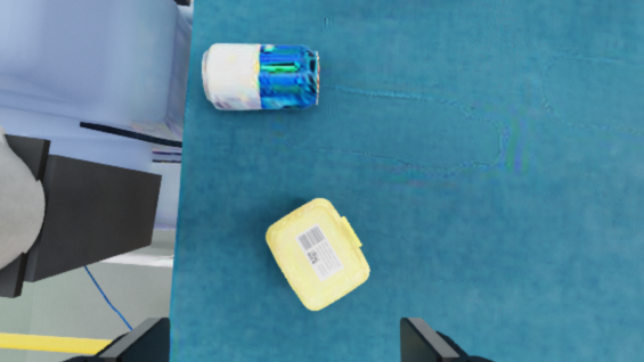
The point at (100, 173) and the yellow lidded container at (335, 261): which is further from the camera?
The point at (100, 173)

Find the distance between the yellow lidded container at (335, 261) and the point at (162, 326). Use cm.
Approx. 22.2 cm

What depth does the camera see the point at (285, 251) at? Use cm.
Approx. 33.5 cm

